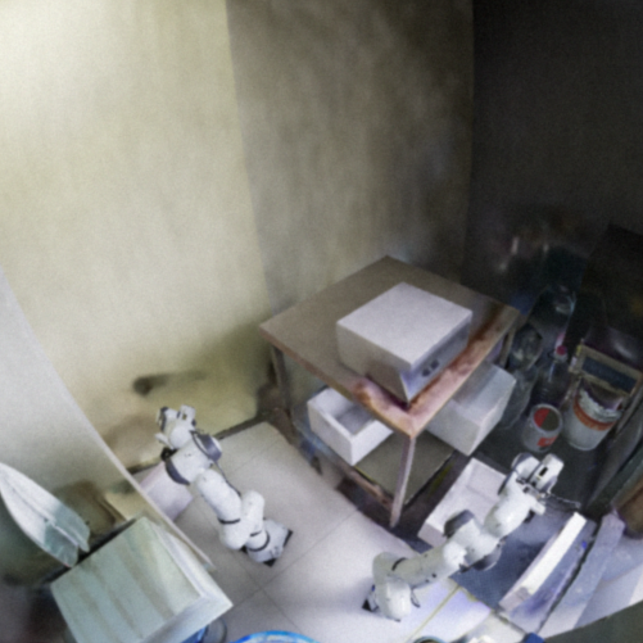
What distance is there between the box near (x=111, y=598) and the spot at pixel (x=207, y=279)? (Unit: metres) 1.26 m.
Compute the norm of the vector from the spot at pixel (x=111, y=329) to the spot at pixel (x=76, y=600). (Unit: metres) 1.07 m.
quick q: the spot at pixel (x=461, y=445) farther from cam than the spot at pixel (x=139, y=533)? Yes.
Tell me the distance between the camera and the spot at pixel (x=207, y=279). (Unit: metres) 1.56 m.
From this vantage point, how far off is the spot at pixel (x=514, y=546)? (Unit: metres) 1.33 m.
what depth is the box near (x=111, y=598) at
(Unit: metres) 0.74 m.
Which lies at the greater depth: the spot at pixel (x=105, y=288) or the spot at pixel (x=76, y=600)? The spot at pixel (x=105, y=288).
